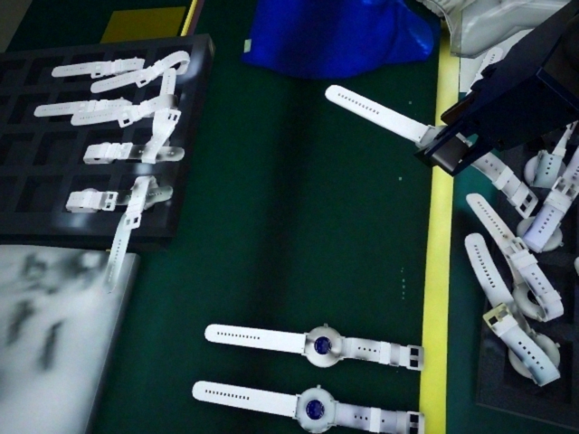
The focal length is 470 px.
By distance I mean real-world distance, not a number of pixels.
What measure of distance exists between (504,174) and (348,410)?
0.935 ft

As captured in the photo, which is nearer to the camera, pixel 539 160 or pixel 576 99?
pixel 576 99

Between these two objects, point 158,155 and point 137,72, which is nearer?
point 158,155

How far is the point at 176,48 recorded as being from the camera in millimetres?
722

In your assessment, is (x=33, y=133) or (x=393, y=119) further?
(x=33, y=133)

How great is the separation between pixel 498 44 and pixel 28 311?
29.19 inches

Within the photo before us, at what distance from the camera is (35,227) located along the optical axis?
2.078 ft

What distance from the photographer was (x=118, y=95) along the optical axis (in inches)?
28.47

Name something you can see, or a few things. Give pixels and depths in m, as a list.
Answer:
- white watch (522, 268): 0.480 m

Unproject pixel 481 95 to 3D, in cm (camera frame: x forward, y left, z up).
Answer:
(34.5, -14.2, 9.0)

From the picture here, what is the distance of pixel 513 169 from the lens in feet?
1.79

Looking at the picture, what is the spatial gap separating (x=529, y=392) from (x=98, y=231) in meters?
0.54

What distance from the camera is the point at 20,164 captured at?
715 millimetres

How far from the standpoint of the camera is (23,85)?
75.9 centimetres

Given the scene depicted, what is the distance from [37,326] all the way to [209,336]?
0.24 meters

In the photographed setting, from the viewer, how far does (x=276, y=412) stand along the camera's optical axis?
50.8 centimetres

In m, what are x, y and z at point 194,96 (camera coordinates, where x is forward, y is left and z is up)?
(0.664, 0.135, 0.171)

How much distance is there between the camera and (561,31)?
0.929 feet
